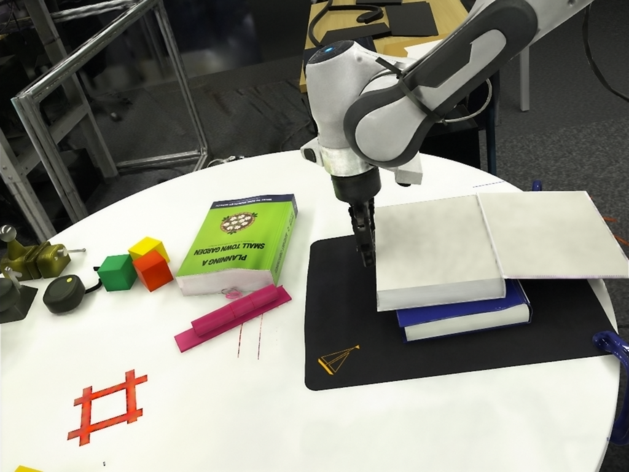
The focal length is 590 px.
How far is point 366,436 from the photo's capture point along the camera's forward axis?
2.447ft

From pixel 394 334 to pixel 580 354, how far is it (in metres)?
0.254

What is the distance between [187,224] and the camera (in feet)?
4.239

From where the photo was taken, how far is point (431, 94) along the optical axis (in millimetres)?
677

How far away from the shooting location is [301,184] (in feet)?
4.377

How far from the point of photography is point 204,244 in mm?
1117

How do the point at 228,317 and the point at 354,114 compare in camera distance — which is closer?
the point at 354,114

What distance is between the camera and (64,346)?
3.355 feet

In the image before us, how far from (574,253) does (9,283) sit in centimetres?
100.6

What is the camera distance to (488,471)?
2.207 feet

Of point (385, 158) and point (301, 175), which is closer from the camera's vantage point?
point (385, 158)

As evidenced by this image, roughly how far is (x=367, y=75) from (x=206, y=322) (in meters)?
0.464

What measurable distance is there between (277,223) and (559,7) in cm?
64.0

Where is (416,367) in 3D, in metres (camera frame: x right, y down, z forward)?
(0.142, 0.182, 0.819)

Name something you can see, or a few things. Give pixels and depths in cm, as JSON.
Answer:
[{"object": "green book", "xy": [238, 260], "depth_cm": 103.6}, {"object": "blue book", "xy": [472, 321], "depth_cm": 84.1}, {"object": "red cube", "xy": [156, 277], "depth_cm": 110.0}, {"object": "white book", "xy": [565, 244], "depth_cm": 87.4}]

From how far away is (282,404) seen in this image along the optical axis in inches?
32.17

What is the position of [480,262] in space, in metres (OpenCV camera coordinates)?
(0.242, 0.038, 0.862)

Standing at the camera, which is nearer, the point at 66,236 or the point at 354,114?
the point at 354,114
